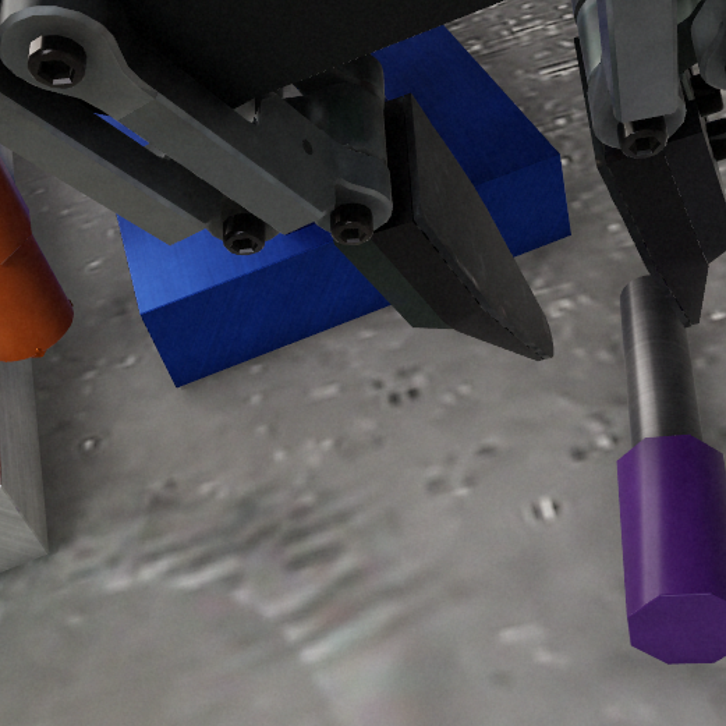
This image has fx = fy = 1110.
Input: How far is the punch at 700,588 from me, looking through this camera? Answer in inches. Answer in a sentence.
Output: I'd estimate 6.2 inches.
Input: How far is pixel 147,112 to the punch at 700,588? Answer in inches. Tell me briefly.
Output: 4.0 inches or so.
Input: Please tell me the depth of pixel 293,60 as seen from the camera. Answer in inches. Tell me briefly.
Output: Close to 4.3 inches.
Input: I want to know how far pixel 34,537 is from the camera. Answer in inches. Tell me briefly.
Output: 8.4 inches, roughly.
Input: Is the separation between pixel 250,354 and the camera under 4 inches? Reply YES or NO.
Output: NO
Input: What's the distance from my viewpoint to pixel 298,56? Answer in inches. Tell me briefly.
Output: 4.3 inches, roughly.
